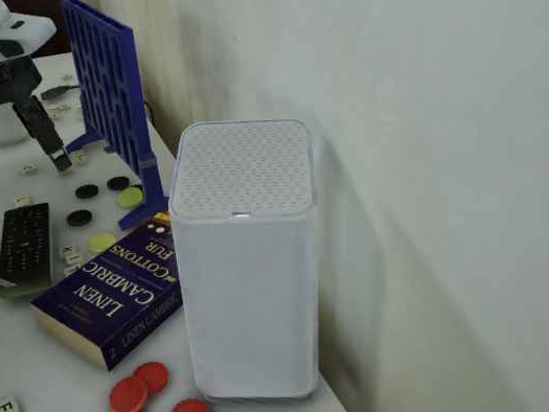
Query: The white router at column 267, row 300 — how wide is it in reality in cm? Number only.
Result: 10.0
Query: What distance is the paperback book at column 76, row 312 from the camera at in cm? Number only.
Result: 50.8
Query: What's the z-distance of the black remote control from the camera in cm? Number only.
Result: 61.4
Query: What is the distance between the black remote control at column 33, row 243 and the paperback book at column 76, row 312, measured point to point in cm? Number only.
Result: 14.4
